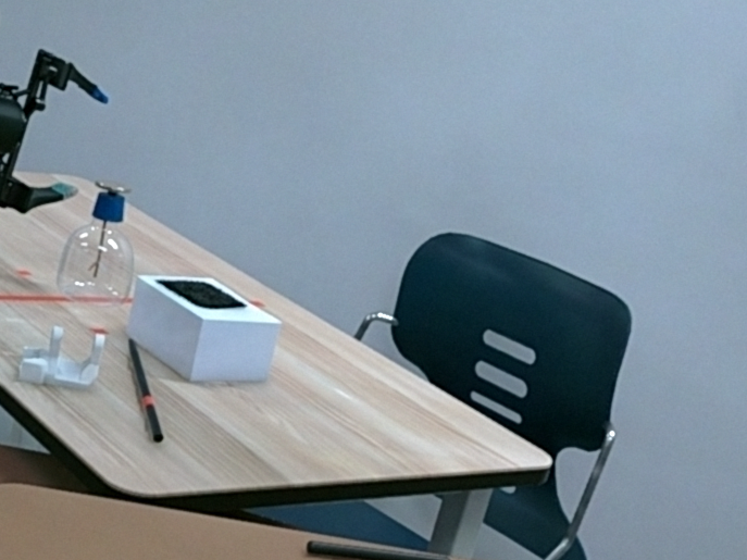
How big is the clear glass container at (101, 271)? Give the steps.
Physical size ~ 10.9 cm
Edge pixels: (87, 305), (108, 222)
Apparent size = sqrt((108 - 87)**2 + (305 - 222)**2) = 86 px
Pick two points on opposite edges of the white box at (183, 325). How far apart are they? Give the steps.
Physical size ~ 18.8 cm
Edge pixels: (129, 315), (275, 344)
Apparent size = sqrt((275 - 129)**2 + (344 - 315)**2) = 149 px
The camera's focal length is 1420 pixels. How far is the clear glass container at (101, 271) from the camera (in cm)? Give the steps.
Depth = focal length * physical size / apparent size = 1420 * 10.9 / 86 = 180.0 cm
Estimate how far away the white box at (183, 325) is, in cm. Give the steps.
Depth = focal length * physical size / apparent size = 1420 * 18.8 / 149 = 179.2 cm
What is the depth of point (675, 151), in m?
2.397
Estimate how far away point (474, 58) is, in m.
2.454
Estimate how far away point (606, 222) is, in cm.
246.1
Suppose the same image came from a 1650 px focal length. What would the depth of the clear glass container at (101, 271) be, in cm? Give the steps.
Depth = focal length * physical size / apparent size = 1650 * 10.9 / 86 = 209.1 cm
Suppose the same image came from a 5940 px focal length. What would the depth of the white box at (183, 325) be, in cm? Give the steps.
Depth = focal length * physical size / apparent size = 5940 * 18.8 / 149 = 749.5 cm
